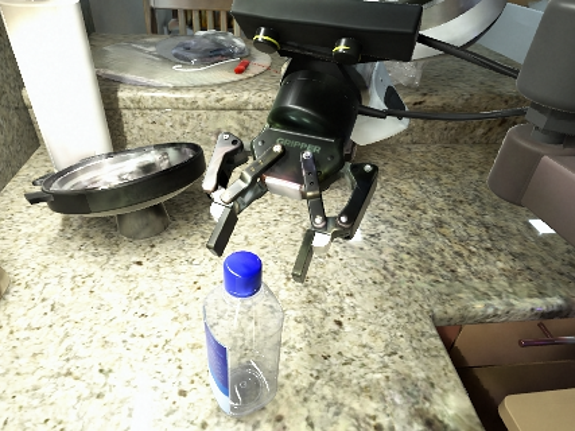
1. What depth would a depth sensor at the camera report for point (326,311), in millimetres? Answer in JSON.
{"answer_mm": 493}
2. Checking: how far is the paper towel roll seen at (43,70) from my camera right now, in millimetres? Answer in JSON.
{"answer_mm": 574}
3. The woven placemat seen at (140,54) or point (209,15): which one is nearer the camera? Answer in JSON.
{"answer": "woven placemat seen at (140,54)"}
4. distance point (133,295) and the woven placemat seen at (140,54)
Measure in millimetres. Answer in JSON.
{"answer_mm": 681}
5. What is the distance between the camera and point (350,200), in millimetres? Answer in JSON.
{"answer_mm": 294}
6. Need to know the nearer one: the water bottle seen at (240,332) or point (133,295). Answer in JSON.
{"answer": "water bottle seen at (240,332)"}
7. Estimate how far the water bottle seen at (240,332) lies from the paper towel roll seen at (43,70) in the physical scene. Measure in millimetres. Answer in JSON.
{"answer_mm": 529}
